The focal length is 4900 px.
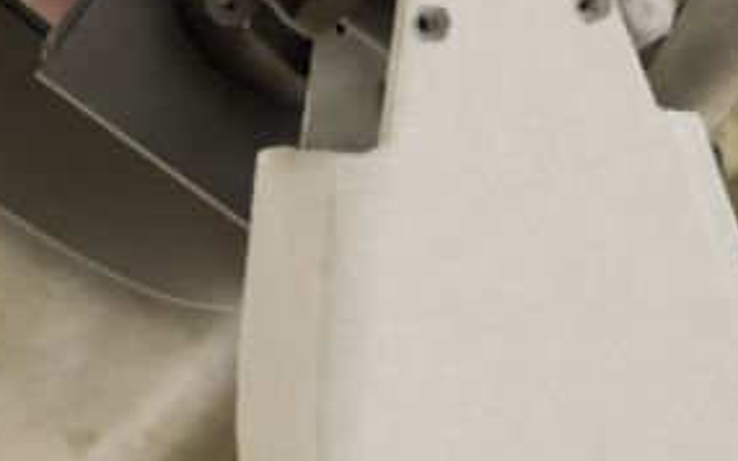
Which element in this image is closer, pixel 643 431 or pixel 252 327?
pixel 643 431

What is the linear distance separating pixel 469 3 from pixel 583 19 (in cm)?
2.2

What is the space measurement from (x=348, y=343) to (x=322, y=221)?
0.077ft

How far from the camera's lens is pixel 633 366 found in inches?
34.95

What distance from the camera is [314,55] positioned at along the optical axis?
0.959m

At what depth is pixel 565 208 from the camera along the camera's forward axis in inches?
34.82

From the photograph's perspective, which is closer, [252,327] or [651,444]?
[651,444]

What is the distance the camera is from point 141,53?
1.032 m

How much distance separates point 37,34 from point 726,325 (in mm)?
313

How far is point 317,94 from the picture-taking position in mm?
958

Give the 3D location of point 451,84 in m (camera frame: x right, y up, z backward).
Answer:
(0.015, 0.026, -0.879)

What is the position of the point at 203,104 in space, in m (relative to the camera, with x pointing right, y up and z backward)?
(-0.035, 0.027, -1.035)

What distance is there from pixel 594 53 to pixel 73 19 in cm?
19.7

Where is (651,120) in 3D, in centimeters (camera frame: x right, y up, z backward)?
(5.1, 2.0, -88.7)

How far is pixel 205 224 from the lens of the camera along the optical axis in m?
1.214

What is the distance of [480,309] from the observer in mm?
882

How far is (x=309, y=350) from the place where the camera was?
888 millimetres

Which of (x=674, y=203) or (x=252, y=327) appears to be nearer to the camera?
(x=674, y=203)

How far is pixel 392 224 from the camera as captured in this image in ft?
2.881

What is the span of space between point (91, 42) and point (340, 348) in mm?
171

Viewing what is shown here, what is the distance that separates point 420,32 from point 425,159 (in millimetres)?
23
